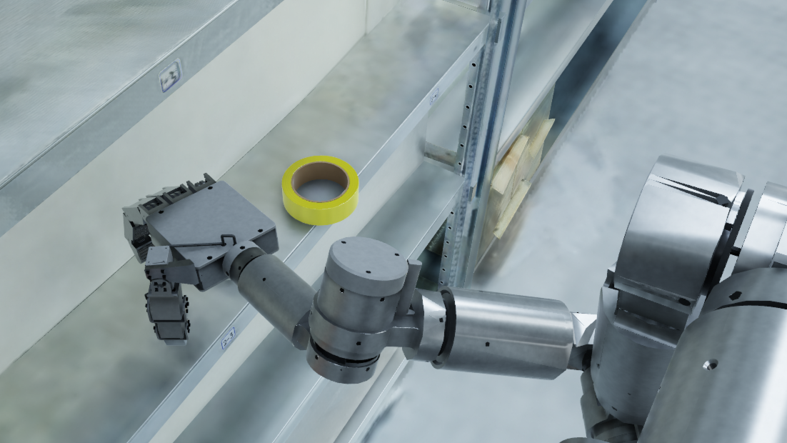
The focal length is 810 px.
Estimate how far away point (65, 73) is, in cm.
64.7
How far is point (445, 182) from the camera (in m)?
1.708
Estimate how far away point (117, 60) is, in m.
0.660
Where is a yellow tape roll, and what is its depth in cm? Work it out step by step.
Pixel: (308, 173)
Edges: (282, 193), (358, 187)
Span in pixels = √((358 − 282)² + (193 − 187)²) = 76 px
Real span ≈ 10.3 cm
Distance = focal length × real span / span in pixels = 810 × 10.3 / 76 = 109.8 cm
